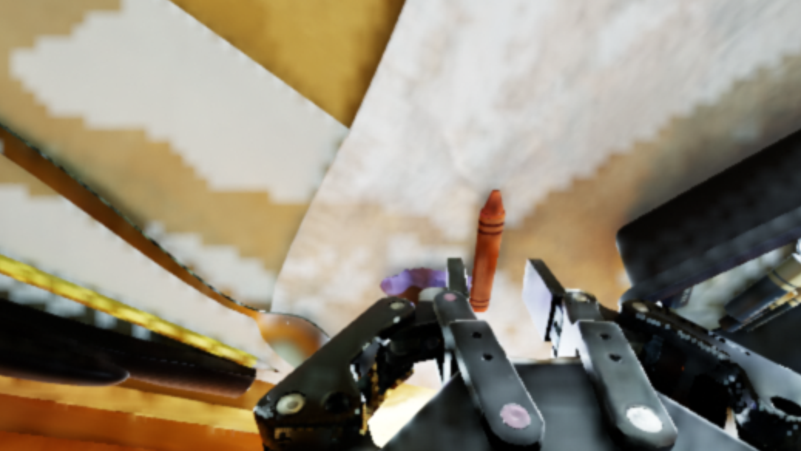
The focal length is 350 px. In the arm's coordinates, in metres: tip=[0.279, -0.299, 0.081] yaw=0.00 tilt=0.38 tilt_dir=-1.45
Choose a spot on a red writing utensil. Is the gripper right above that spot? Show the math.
Red writing utensil: pixel (479, 298)
Where the gripper would land: (487, 255)
Error right in the picture ~ 0.000 m
Error up in the picture ~ -0.035 m
Picture right, in the arm's axes = (cos(yaw), sin(yaw)) = (cos(0.00), sin(0.00)) = (1.000, 0.000)
Picture up, in the arm's axes = (-sin(yaw), cos(yaw)) = (0.000, 1.000)
Move = error right * picture right + error up * picture up = 0.000 * (1.000, 0.000) + (-0.035) * (0.000, 1.000) = (0.000, -0.035) m
Target = tip + move = (0.279, -0.299) + (0.000, -0.035) = (0.279, -0.334) m
Distance to move = sqrt(0.000**2 + (-0.035)**2) = 0.035 m
Lined up (within 0.02 m)? 0.035 >= 0.02, so no
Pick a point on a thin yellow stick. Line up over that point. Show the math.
Thin yellow stick: pixel (125, 311)
Where the gripper would land: (487, 255)
Error right in the picture ~ -0.202 m
Error up in the picture ~ -0.042 m
Picture right, in the arm's axes = (cos(yaw), sin(yaw)) = (cos(0.00), sin(0.00)) = (1.000, 0.000)
Picture up, in the arm's axes = (-sin(yaw), cos(yaw)) = (0.000, 1.000)
Move = error right * picture right + error up * picture up = -0.202 * (1.000, 0.000) + (-0.042) * (0.000, 1.000) = (-0.202, -0.042) m
Target = tip + move = (0.279, -0.299) + (-0.202, -0.042) = (0.077, -0.341) m
Distance to move = sqrt((-0.202)**2 + (-0.042)**2) = 0.206 m
Lined up before the move (within 0.02 m)? 0.206 >= 0.02, so no
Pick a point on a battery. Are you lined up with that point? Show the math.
Battery: pixel (798, 272)
Where the gripper would land: (487, 255)
Error right in the picture ~ 0.171 m
Error up in the picture ~ -0.009 m
Picture right, in the arm's axes = (cos(yaw), sin(yaw)) = (cos(0.00), sin(0.00)) = (1.000, 0.000)
Picture up, in the arm's axes = (-sin(yaw), cos(yaw)) = (0.000, 1.000)
Move = error right * picture right + error up * picture up = 0.171 * (1.000, 0.000) + (-0.009) * (0.000, 1.000) = (0.171, -0.009) m
Target = tip + move = (0.279, -0.299) + (0.171, -0.009) = (0.450, -0.308) m
Distance to move = sqrt(0.171**2 + (-0.009)**2) = 0.171 m
Lined up (within 0.02 m)? 0.171 >= 0.02, so no
